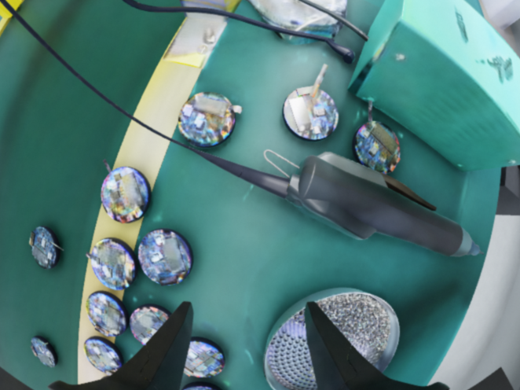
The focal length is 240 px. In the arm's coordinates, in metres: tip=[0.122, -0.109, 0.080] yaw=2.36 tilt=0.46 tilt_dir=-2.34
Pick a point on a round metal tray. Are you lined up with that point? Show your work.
Round metal tray: at (280, 354)
Going straight down, the gripper lands at: (249, 273)
Offset right in the picture ≈ 0.025 m
Offset up in the picture ≈ -0.072 m
Picture right, in the arm's axes = (cos(yaw), sin(yaw)) = (cos(2.36), sin(2.36)) = (-0.710, 0.704)
Picture up, in the arm's axes = (-sin(yaw), cos(yaw)) = (-0.704, -0.710)
Move = offset right × picture right + offset up × picture up = 0.025 × (-0.710, 0.704) + (-0.072) × (-0.704, -0.710) = (0.033, 0.069) m
New position = tip + move = (0.122, -0.109) + (0.033, 0.069) = (0.155, -0.040) m
Length of the move = √(0.033² + 0.069²) = 0.076 m
Lined up (within 0.02 m)? 0.076 ≥ 0.02, so no
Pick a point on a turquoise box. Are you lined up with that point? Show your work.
Turquoise box: at (443, 91)
Going straight down, the gripper lands at: (249, 273)
Offset right in the picture ≈ 0.129 m
Offset up in the picture ≈ 0.125 m
Picture right, in the arm's axes = (cos(yaw), sin(yaw)) = (cos(2.36), sin(2.36)) = (-0.710, 0.704)
Picture up, in the arm's axes = (-sin(yaw), cos(yaw)) = (-0.704, -0.710)
Move = offset right × picture right + offset up × picture up = 0.129 × (-0.710, 0.704) + 0.125 × (-0.704, -0.710) = (-0.180, 0.002) m
New position = tip + move = (0.122, -0.109) + (-0.180, 0.002) = (-0.058, -0.107) m
Length of the move = √((-0.180)² + 0.002²) = 0.180 m
Lined up (within 0.02 m)? 0.180 ≥ 0.02, so no
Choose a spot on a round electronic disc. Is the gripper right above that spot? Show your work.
Round electronic disc: at (368, 146)
Going straight down, the gripper lands at: (249, 273)
Offset right in the picture ≈ 0.094 m
Offset up in the picture ≈ 0.098 m
Picture right, in the arm's axes = (cos(yaw), sin(yaw)) = (cos(2.36), sin(2.36)) = (-0.710, 0.704)
Picture up, in the arm's axes = (-sin(yaw), cos(yaw)) = (-0.704, -0.710)
Move = offset right × picture right + offset up × picture up = 0.094 × (-0.710, 0.704) + 0.098 × (-0.704, -0.710) = (-0.136, -0.003) m
New position = tip + move = (0.122, -0.109) + (-0.136, -0.003) = (-0.014, -0.112) m
Length of the move = √((-0.136)² + (-0.003)²) = 0.136 m
Lined up (within 0.02 m)? 0.136 ≥ 0.02, so no
